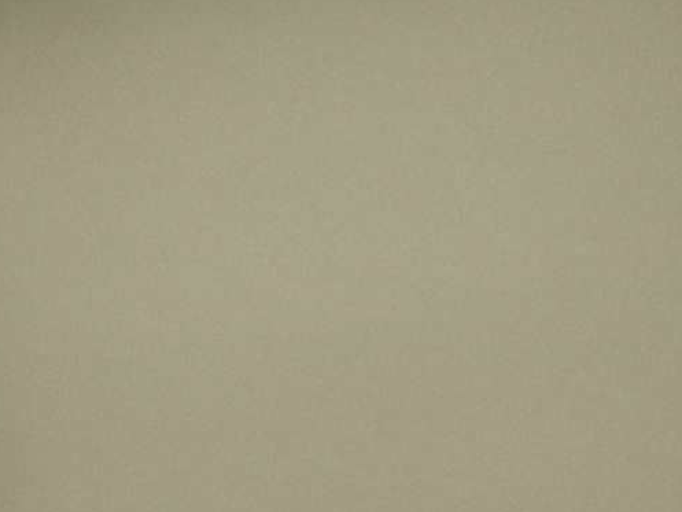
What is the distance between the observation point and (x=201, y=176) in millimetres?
447

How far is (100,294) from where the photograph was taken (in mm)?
465

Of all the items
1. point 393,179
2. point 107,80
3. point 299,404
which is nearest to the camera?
point 107,80

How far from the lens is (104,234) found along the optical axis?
45.3 centimetres

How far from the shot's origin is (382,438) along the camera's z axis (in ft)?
1.693

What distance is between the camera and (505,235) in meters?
0.476

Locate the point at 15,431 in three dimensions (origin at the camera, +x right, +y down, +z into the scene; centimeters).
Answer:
(-7.9, 4.3, 49.1)

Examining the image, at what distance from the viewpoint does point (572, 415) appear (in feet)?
1.717

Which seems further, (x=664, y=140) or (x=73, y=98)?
(x=664, y=140)

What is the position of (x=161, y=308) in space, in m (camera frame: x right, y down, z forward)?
(-0.042, 0.012, 0.472)

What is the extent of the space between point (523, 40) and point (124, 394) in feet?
0.435

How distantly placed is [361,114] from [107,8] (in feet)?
0.208

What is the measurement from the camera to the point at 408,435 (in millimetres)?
517

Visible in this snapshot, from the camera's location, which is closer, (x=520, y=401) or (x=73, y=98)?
(x=73, y=98)

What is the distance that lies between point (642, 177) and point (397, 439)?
0.321 feet

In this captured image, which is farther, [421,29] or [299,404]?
[299,404]

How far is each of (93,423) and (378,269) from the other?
0.081 metres

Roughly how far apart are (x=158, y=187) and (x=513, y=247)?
0.088 m

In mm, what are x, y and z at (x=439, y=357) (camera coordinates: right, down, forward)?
(24, 25, 500)

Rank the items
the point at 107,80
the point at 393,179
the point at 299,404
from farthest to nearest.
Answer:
the point at 299,404
the point at 393,179
the point at 107,80

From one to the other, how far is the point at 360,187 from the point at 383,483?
0.339 ft

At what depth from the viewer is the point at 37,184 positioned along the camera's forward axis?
1.445 feet

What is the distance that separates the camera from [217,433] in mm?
504
